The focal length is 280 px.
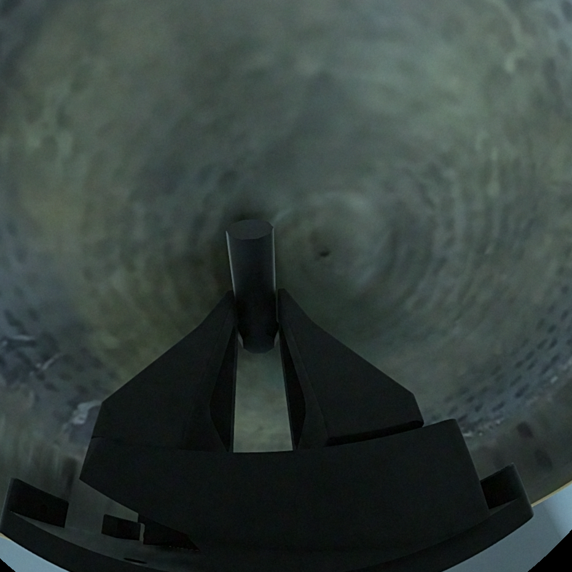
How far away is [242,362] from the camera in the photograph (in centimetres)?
14.8

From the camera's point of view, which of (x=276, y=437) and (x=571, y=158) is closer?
(x=571, y=158)

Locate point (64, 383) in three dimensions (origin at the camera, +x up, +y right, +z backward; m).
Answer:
(-0.052, -0.109, -0.102)

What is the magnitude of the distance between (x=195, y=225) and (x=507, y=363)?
0.642ft

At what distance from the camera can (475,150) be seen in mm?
80

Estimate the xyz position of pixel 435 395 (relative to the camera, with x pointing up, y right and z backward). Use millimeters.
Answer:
(-76, 100, -160)

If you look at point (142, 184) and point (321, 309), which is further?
point (321, 309)

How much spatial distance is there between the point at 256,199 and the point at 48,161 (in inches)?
2.94

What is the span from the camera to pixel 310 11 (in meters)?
0.046

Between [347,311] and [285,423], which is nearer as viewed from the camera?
[347,311]

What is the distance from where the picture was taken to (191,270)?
0.112 m

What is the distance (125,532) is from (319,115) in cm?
15.0

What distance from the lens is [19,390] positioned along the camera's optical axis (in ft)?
0.269

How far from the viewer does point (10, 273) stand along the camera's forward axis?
6.7cm

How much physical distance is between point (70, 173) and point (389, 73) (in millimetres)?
103

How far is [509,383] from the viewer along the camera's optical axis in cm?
13.8

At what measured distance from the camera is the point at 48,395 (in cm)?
9.6
